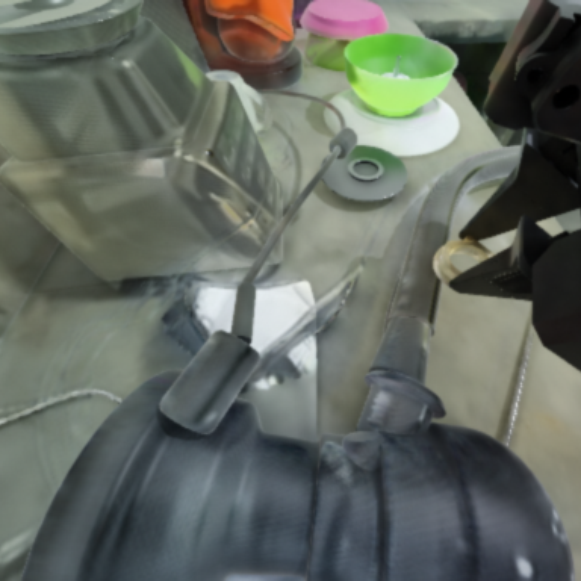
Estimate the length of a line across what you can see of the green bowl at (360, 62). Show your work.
Physical size ~ 14.1 cm
Edge pixels: (346, 74), (452, 74)
Size in pixels = 452 - 346 = 106 px
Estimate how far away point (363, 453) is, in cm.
12.5
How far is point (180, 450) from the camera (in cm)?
10.9
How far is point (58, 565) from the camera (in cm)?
8.2
